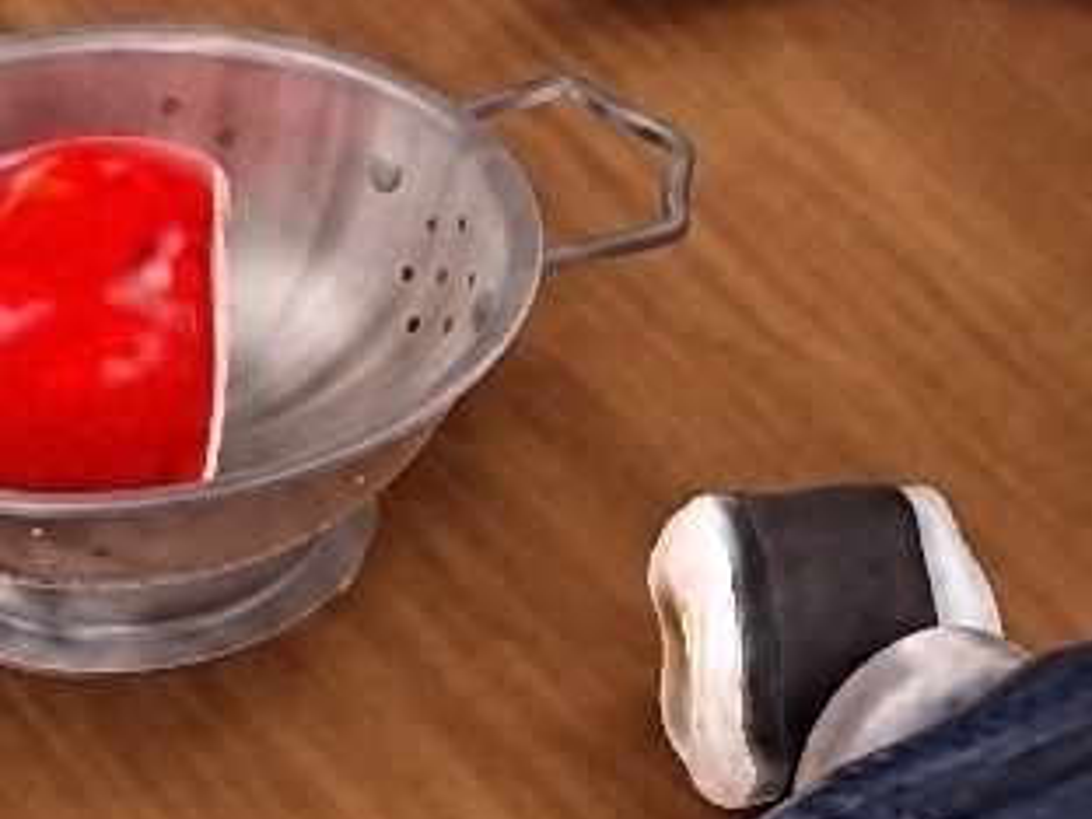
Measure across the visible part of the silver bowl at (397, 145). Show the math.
True span ≈ 6.4 cm
Opposite edges: (348, 52), (348, 583)
Span in pixels = 583 − 52 = 531 px
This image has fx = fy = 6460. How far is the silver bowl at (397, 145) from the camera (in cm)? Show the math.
Depth = focal length × true span / span in pixels = 6460 × 6.4 / 531 = 77.9 cm
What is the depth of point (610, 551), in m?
0.737
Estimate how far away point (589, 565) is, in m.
0.735
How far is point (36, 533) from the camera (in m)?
0.712
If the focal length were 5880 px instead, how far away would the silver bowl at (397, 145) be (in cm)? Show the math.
Depth = focal length × true span / span in pixels = 5880 × 6.4 / 531 = 70.9 cm
